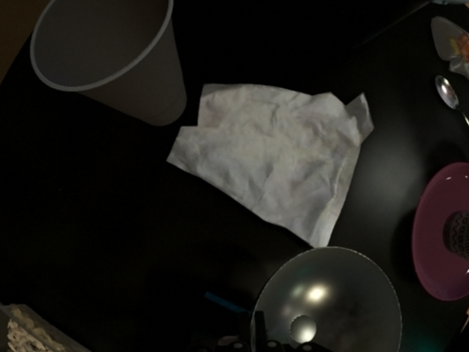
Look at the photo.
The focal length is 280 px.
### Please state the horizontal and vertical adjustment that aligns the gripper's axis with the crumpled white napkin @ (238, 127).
To center the crumpled white napkin @ (238, 127) on the tool axis, the gripper moves 0.8 cm to the left and 14.6 cm up.

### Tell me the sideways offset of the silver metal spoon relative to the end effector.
About 27.5 cm to the right.

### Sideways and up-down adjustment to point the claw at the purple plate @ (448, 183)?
Slide 27.5 cm to the right and 9.0 cm up.

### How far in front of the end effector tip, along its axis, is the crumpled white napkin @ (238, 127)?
14.0 cm ahead.

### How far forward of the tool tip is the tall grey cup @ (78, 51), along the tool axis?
The tall grey cup @ (78, 51) is 2.5 cm ahead.

